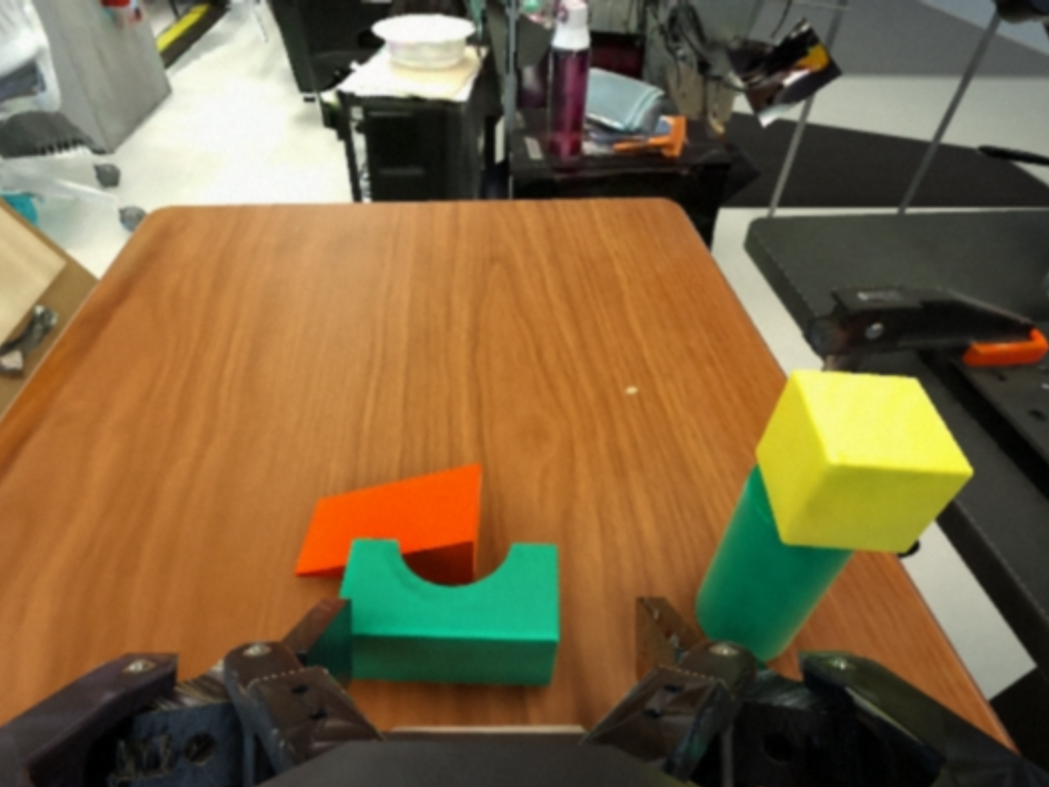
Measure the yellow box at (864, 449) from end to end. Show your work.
Real size ≈ 4.0 cm
Endpoints: (857, 549), (870, 375)
Size in pixels = √((870 - 857)² + (549 - 375)²) = 174 px
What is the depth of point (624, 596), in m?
0.20
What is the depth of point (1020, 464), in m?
0.26
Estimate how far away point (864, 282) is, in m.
0.36
